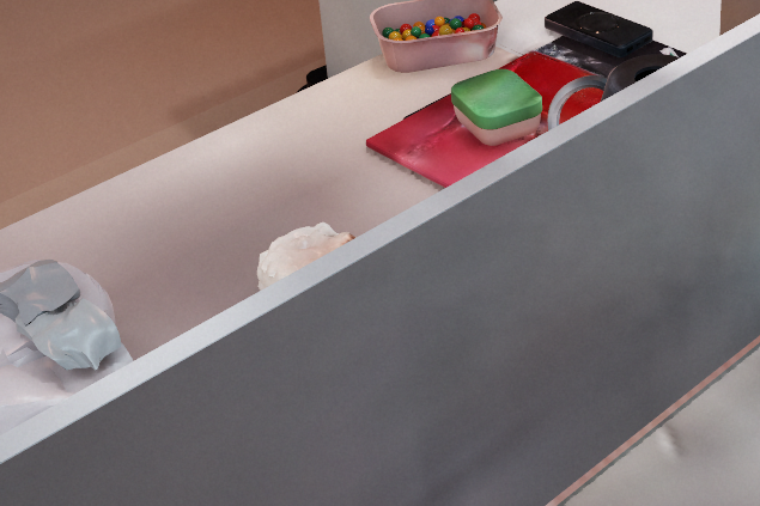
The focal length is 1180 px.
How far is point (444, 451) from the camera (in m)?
0.81
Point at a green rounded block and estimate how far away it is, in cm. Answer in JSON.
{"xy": [500, 120], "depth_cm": 135.5}
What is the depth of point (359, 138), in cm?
143.9
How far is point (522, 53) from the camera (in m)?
1.59
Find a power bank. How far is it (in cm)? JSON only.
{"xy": [602, 23], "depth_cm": 160.3}
